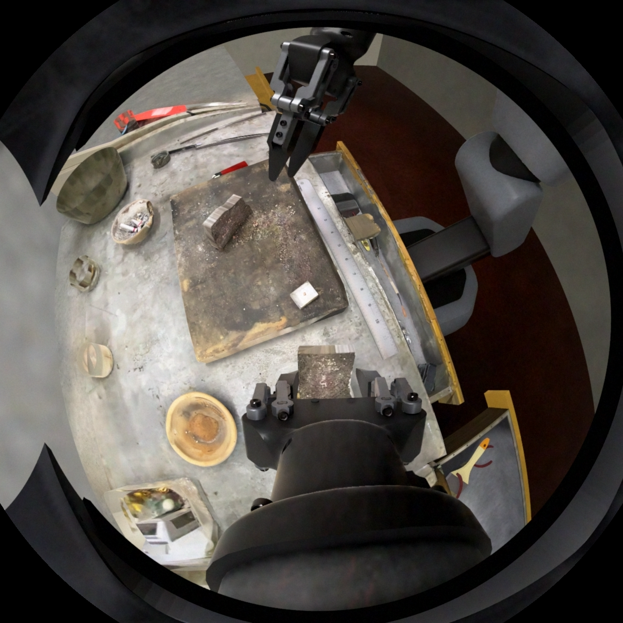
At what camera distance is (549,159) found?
0.679 feet

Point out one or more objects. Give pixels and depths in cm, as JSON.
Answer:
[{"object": "ashtray bowl", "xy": [145, 207], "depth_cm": 36.0}, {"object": "olive-grey pot", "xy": [94, 175], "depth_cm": 37.8}, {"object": "steel ruler", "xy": [372, 312], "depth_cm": 34.5}, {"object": "cream-yellow bowl", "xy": [197, 412], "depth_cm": 29.6}]

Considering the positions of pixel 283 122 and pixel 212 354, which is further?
pixel 212 354

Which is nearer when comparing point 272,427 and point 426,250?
point 272,427

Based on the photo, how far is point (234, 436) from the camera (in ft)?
0.878

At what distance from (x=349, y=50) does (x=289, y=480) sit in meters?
0.254

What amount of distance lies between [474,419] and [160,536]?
0.696 metres

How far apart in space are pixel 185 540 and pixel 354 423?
37.1cm

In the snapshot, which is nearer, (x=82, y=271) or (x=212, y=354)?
(x=212, y=354)

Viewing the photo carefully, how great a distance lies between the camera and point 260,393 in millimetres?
132

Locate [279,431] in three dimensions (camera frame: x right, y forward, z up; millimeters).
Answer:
(-14, 101, -53)

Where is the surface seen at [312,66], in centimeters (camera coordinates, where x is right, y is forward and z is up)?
(0.1, 11.3, 16.5)

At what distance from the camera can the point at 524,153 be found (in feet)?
0.805

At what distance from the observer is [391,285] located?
599 mm

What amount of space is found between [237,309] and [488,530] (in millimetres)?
934

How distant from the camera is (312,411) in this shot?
0.398 ft

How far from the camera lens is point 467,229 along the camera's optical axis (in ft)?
2.190

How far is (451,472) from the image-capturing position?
47.4cm
